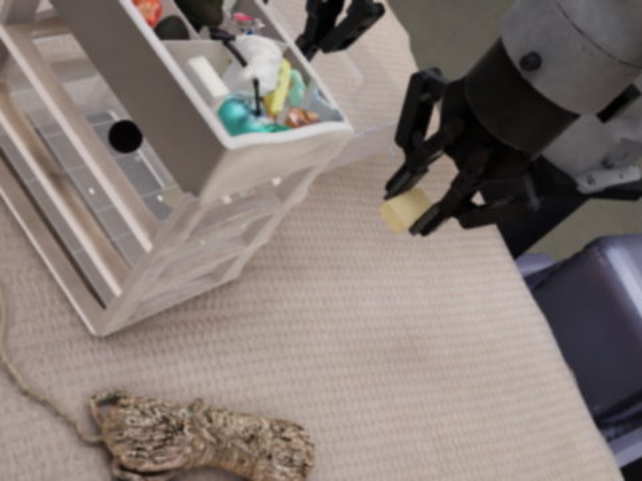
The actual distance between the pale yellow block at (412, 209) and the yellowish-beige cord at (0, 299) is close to 32 cm.
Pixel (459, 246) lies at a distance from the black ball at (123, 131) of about 43 cm.
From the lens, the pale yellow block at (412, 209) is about 68 cm away.
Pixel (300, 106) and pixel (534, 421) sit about 44 cm from each other.
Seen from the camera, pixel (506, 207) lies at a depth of 61 cm.
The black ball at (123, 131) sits 70 cm from the camera.
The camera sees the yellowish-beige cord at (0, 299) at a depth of 67 cm.
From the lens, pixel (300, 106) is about 66 cm away.
